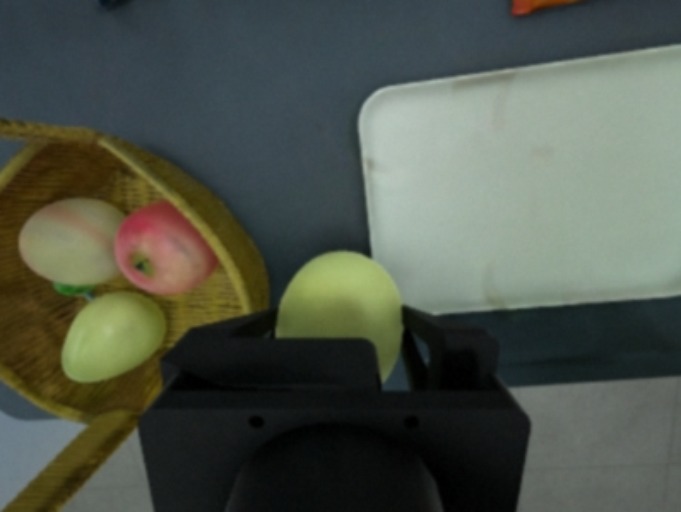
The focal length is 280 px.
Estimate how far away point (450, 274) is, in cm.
28.9
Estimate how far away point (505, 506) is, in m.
0.079
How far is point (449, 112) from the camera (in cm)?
25.5
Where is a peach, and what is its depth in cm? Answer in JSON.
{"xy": [55, 230], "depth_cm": 23.0}
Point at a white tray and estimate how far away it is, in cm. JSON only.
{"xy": [474, 201], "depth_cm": 27.1}
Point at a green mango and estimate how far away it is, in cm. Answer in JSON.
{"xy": [113, 345], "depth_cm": 25.9}
